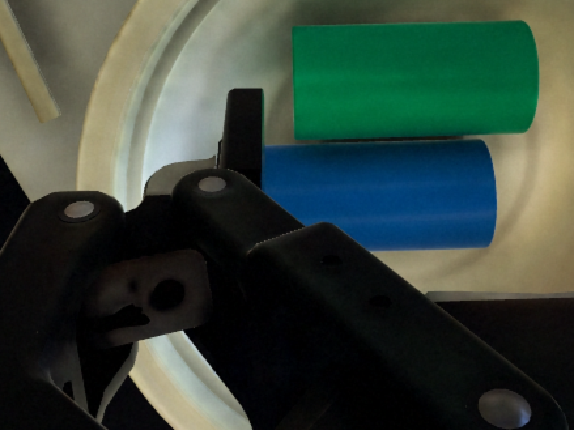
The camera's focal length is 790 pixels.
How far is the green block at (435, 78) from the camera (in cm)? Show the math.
Physical size ≈ 5.9 cm
Opposite edges: (293, 82), (538, 76)
Apparent size = √((538 − 293)² + (82 − 76)²) = 245 px
Depth = focal length × physical size / apparent size = 790 × 5.9 / 245 = 19.0 cm
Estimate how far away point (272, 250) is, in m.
0.093
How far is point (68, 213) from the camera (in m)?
0.108
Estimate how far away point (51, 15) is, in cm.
21.8
